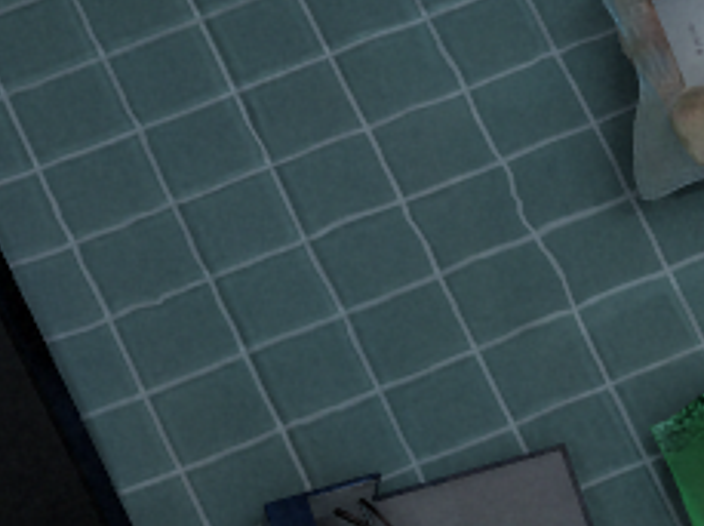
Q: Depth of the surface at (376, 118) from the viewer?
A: 255 cm.
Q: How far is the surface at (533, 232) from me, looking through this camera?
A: 253 cm.
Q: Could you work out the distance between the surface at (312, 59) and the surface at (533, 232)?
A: 13 cm.
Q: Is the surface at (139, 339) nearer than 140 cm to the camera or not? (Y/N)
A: N.
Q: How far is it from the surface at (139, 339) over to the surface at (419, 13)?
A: 20 cm.
